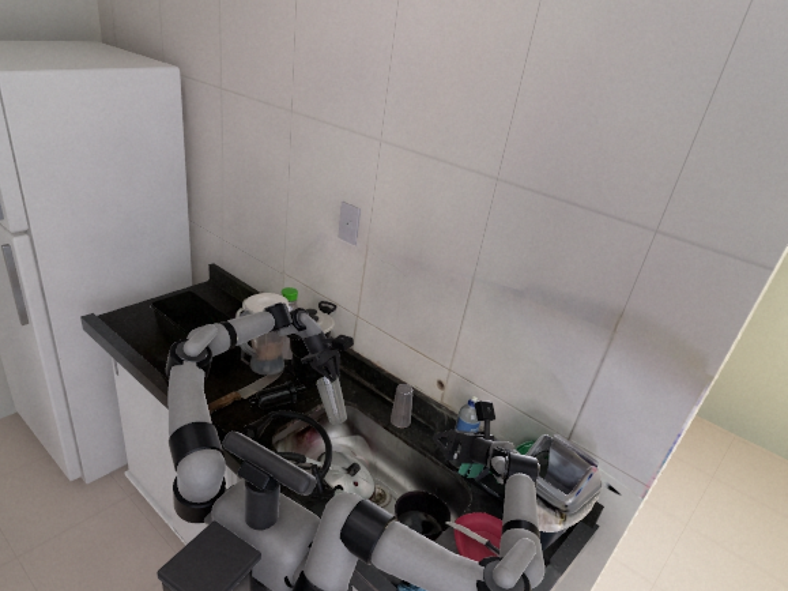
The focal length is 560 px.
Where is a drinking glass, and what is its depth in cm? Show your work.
Position in the image: (332, 394)
Edge pixels: (326, 377), (341, 423)
Apparent span = √((341 − 326)² + (423 − 377)²) = 48 px
True span ≈ 12.8 cm
Depth = focal length × true span ÷ apparent span = 560 × 12.8 ÷ 48 = 149.3 cm
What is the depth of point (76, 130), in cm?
182.2
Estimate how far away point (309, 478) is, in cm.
89.7
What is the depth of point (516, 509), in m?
0.982
